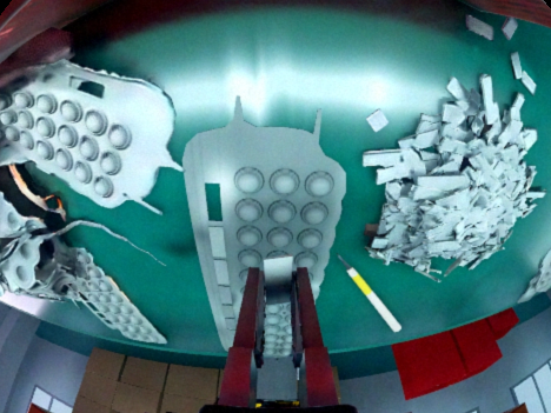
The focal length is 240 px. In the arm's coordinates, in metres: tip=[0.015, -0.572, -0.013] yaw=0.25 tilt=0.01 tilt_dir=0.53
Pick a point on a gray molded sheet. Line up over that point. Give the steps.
Gray molded sheet: at (286, 175)
Going straight down, the gripper lands at: (277, 200)
Error right in the picture ≈ 0.006 m
Error up in the picture ≈ 0.019 m
Picture right, in the arm's axes = (cos(yaw), sin(yaw)) = (cos(0.25), sin(0.25)) = (0.969, 0.247)
Picture up, in the arm's axes = (-sin(yaw), cos(yaw)) = (-0.247, 0.969)
Move = error right · picture right + error up · picture up = 0.006 · (0.969, 0.247) + 0.019 · (-0.247, 0.969) = (0.001, 0.020) m
Goal = tip + move = (0.015, -0.572) + (0.001, 0.020) = (0.016, -0.552) m
Distance to move = √(0.001² + 0.020²) = 0.02002 m
Lined up before the move (within 0.02 m)? 0.02002 ≥ 0.02, so no
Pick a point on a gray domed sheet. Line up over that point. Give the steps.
Gray domed sheet: at (119, 157)
Going straight down, the gripper lands at: (277, 200)
Error right in the picture ≈ -0.112 m
Error up in the picture ≈ 0.039 m
Picture right, in the arm's axes = (cos(yaw), sin(yaw)) = (cos(0.25), sin(0.25)) = (0.969, 0.247)
Picture up, in the arm's axes = (-sin(yaw), cos(yaw)) = (-0.247, 0.969)
Move = error right · picture right + error up · picture up = -0.112 · (0.969, 0.247) + 0.039 · (-0.247, 0.969) = (-0.118, 0.010) m
Goal = tip + move = (0.015, -0.572) + (-0.118, 0.010) = (-0.103, -0.562) m
Distance to move = √((-0.118)² + 0.010²) = 0.118 m
Lined up before the move (within 0.02 m)? 0.118 ≥ 0.02, so no
